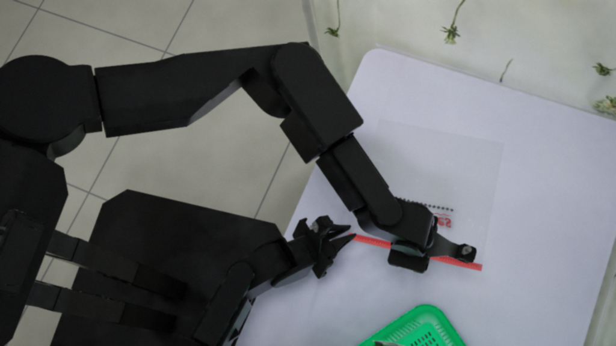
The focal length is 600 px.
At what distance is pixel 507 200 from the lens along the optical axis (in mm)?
1190

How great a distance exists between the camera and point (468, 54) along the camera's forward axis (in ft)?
4.09

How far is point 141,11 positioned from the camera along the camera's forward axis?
2346 mm

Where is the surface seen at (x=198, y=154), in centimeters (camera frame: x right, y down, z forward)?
(-39.0, -6.7, 212.2)

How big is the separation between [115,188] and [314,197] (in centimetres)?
112.0

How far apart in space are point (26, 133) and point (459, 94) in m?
0.86

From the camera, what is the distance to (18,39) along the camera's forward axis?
2379 millimetres

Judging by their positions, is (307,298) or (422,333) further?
(307,298)

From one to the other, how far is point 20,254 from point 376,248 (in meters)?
0.70

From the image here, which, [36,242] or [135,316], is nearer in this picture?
[36,242]

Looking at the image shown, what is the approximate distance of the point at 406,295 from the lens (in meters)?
1.16

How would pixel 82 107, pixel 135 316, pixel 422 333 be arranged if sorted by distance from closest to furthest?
pixel 82 107 < pixel 422 333 < pixel 135 316

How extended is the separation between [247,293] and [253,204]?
3.315 ft

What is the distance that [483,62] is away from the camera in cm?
125.1

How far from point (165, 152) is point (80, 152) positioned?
0.32 metres

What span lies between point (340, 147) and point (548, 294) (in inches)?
20.87

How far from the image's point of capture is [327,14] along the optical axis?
1364mm

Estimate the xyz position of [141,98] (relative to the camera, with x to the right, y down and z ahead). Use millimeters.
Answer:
(-232, -104, 832)

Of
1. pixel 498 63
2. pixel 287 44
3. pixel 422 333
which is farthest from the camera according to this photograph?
pixel 498 63

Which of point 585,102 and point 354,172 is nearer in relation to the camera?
point 354,172

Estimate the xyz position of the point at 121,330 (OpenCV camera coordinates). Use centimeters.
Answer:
(-53.3, 45.0, 170.9)

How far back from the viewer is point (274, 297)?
1.19 m

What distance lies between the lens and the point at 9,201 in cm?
72.6
